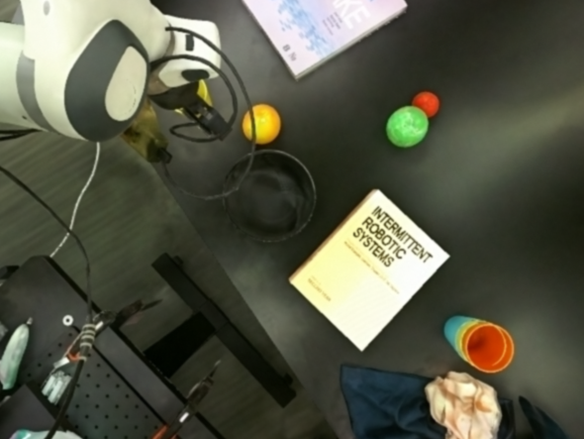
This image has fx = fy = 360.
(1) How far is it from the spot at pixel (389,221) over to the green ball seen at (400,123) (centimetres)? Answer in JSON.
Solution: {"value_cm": 18.5}
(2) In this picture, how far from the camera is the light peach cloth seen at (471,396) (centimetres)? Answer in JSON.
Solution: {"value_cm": 63.4}
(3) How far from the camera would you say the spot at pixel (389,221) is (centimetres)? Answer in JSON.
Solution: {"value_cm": 68.9}
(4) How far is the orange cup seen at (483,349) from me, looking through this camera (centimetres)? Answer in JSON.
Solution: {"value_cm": 65.4}
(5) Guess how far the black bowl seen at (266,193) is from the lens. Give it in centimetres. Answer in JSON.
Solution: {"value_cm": 70.5}
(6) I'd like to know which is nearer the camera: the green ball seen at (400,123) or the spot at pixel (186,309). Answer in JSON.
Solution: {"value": "green ball seen at (400,123)"}
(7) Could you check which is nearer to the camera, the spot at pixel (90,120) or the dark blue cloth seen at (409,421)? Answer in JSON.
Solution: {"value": "spot at pixel (90,120)"}
